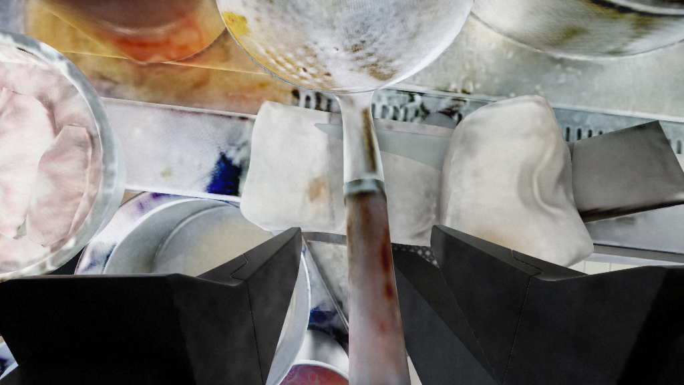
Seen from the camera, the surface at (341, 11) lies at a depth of 274mm.
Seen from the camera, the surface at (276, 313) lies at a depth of 78mm.
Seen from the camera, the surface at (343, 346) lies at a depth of 468mm.
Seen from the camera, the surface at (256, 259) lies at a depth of 72mm.
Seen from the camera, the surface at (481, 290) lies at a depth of 76mm.
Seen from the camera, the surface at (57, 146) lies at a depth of 151mm.
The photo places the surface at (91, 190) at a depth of 164mm.
